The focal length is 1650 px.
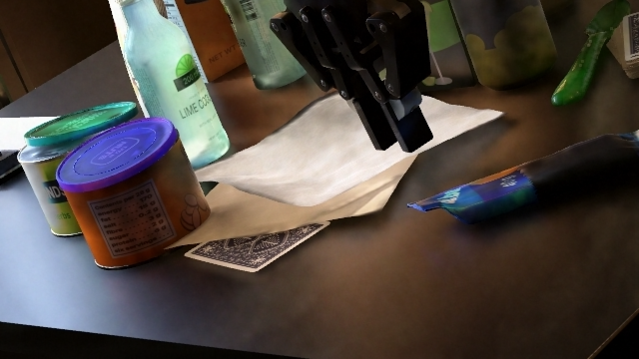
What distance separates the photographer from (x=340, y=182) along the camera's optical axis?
1038mm

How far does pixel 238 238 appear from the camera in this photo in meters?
1.052

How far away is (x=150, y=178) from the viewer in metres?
1.062

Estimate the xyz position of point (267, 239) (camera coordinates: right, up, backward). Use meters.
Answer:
(-0.033, -0.038, -1.032)

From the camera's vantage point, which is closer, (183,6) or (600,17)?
(600,17)

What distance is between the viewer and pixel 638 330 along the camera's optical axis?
0.778m

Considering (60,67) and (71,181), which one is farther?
(60,67)

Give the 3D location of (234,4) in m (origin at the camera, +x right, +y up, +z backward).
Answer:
(-0.068, 0.140, -1.318)

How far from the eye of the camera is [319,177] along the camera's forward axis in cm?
107.8

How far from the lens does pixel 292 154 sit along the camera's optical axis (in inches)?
44.54

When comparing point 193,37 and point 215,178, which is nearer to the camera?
point 215,178

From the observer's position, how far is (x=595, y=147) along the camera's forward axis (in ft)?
3.077

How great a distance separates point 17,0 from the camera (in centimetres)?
226.7

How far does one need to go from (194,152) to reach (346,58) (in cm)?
25.8

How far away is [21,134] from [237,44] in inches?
8.46

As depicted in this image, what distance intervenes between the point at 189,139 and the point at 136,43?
0.265 ft

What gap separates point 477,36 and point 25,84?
1271mm
